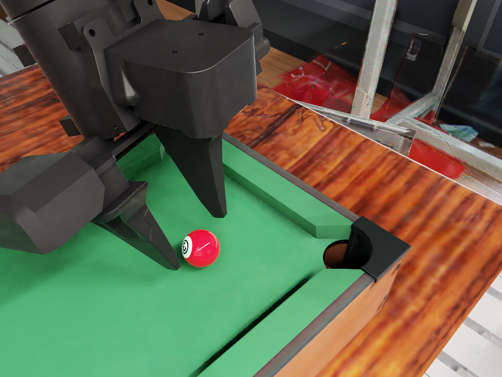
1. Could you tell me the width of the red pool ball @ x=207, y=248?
0.025 metres
